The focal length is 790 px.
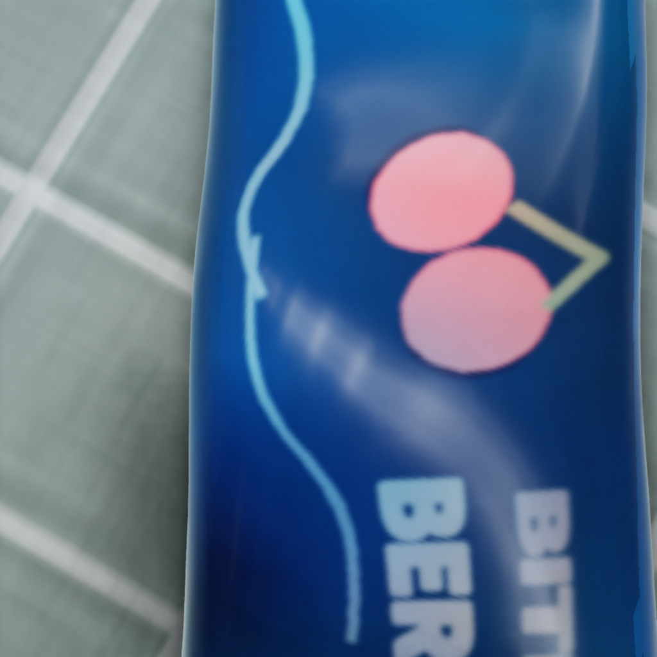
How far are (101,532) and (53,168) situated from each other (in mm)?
49

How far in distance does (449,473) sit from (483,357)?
1.2 cm

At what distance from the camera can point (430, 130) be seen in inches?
3.11

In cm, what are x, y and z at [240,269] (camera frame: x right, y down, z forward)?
(-0.9, -0.6, 7.8)

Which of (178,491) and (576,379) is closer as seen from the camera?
(576,379)

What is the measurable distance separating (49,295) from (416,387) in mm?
56

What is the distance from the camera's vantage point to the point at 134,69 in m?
0.11

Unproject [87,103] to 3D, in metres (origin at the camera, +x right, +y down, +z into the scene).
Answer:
(-0.033, -0.031, 0.107)

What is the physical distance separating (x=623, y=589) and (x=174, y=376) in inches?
2.34

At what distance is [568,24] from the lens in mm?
81

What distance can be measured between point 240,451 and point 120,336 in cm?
3.5

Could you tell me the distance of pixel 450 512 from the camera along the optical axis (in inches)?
2.99

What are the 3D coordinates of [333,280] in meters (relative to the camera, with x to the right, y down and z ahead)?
(0.000, -0.005, 0.075)

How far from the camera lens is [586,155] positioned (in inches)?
3.12

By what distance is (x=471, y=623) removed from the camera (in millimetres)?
76

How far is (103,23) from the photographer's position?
10.8 cm

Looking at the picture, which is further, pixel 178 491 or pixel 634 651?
pixel 178 491

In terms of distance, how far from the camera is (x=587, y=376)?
0.08m

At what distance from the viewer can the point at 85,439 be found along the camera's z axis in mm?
104
